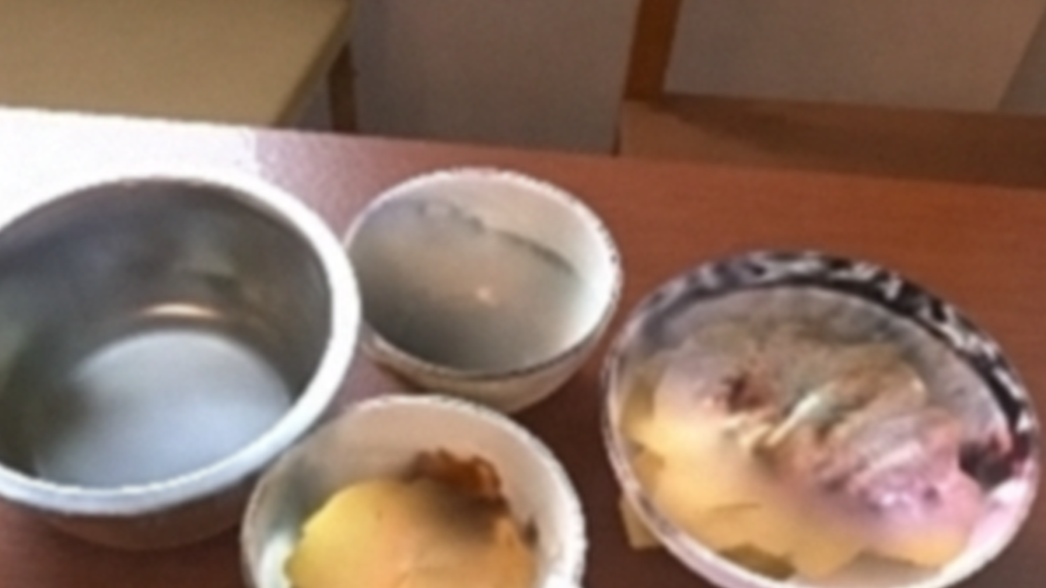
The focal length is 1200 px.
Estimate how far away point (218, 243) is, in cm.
50.7
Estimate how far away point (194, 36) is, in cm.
115.3
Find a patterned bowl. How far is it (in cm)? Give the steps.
Position in the image: (900, 474)
Edge pixels: (606, 432), (1039, 432)
Apparent size = 1039 - 606 = 433 px
Actual size: about 15.0 cm
Distance = focal length * actual size / apparent size = 1200 * 15.0 / 433 = 41.6 cm
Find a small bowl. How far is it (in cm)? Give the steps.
Position in the image: (344, 551)
Edge pixels: (242, 551), (584, 551)
Apparent size = 584 - 242 = 342 px
Actual size: about 11.3 cm
Distance = focal length * actual size / apparent size = 1200 * 11.3 / 342 = 39.6 cm
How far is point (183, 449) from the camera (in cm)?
49.3
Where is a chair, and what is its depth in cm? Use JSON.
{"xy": [176, 15], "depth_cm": 117.2}
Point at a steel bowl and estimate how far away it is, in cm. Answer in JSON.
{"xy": [138, 386], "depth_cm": 51.2}
